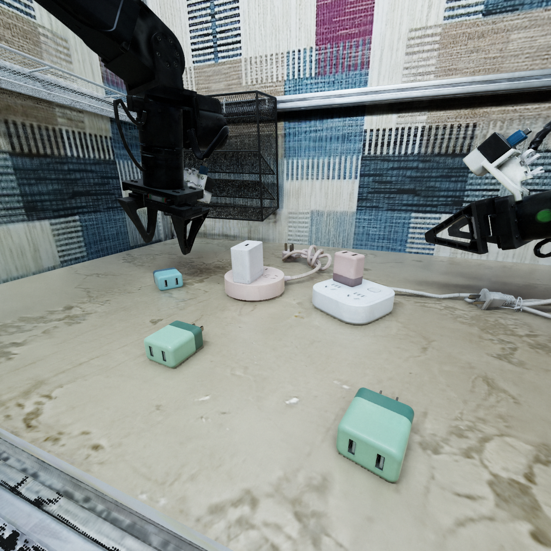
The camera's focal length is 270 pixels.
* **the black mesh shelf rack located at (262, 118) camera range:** 68.3 cm
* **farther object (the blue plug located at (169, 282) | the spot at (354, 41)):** the spot at (354, 41)
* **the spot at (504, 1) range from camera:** 53.6 cm
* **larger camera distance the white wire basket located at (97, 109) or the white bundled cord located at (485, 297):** the white wire basket
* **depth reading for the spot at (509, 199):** 32.2 cm
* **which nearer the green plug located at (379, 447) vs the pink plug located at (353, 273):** the green plug
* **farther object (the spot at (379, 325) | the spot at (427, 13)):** the spot at (427, 13)
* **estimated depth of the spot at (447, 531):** 14.7 cm
